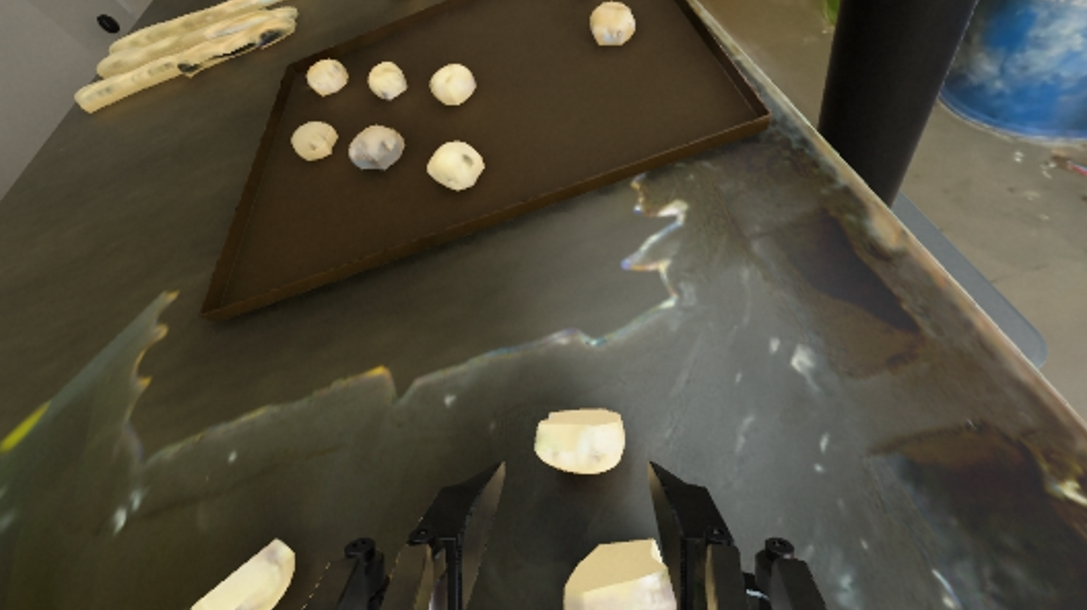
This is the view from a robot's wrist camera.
width check, the pale cream chunk near [588, 452] vs 61 mm: is it wider
(Y/N) -> N
